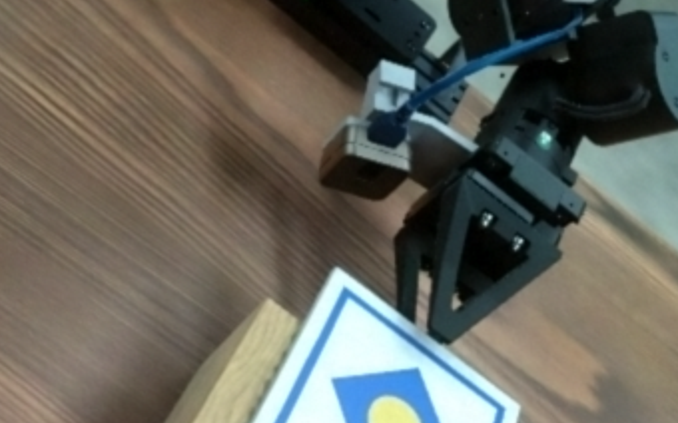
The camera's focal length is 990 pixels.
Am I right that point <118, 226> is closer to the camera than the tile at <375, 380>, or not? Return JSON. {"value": false}
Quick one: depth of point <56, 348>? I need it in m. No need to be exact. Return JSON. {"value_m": 0.49}
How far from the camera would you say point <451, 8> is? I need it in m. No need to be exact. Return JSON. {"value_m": 0.60}
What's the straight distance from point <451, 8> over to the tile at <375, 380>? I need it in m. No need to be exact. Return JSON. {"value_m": 0.25}
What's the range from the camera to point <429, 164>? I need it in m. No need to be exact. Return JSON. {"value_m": 0.56}
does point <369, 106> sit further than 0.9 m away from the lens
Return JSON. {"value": false}
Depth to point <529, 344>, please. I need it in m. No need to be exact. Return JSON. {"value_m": 0.67}
